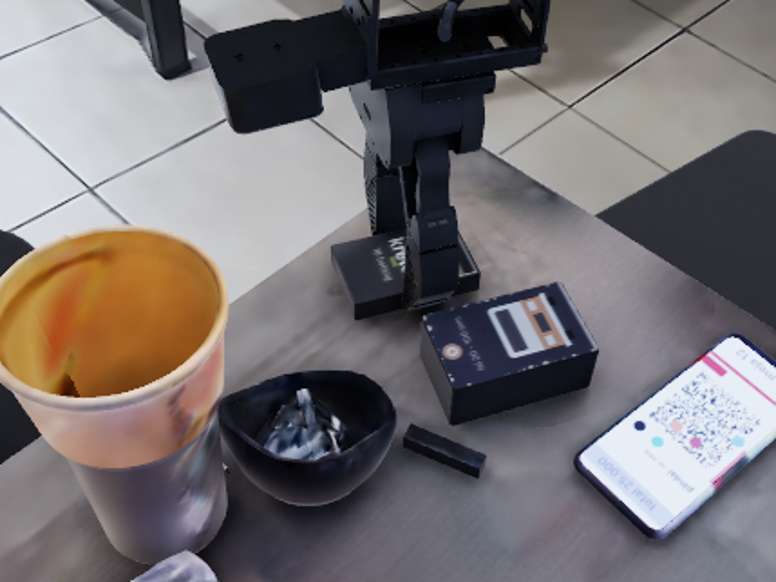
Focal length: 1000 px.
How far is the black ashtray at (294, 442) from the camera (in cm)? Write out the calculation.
Real size ≈ 9.0 cm
Opposite edges: (238, 465), (392, 403)
Size in pixels = √((392 - 238)² + (465 - 403)²) = 166 px
Distance = focal length × real size / size in pixels = 1000 × 9.0 / 166 = 54.2 cm
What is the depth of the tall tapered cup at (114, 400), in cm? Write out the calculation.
Real size ≈ 9.3 cm
Opposite edges: (50, 445), (225, 324)
Size in pixels = √((225 - 50)² + (445 - 324)²) = 213 px
Distance = focal length × real size / size in pixels = 1000 × 9.3 / 213 = 43.7 cm
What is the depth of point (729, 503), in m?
0.590
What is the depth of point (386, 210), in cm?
66.6
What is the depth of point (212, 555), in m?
0.538
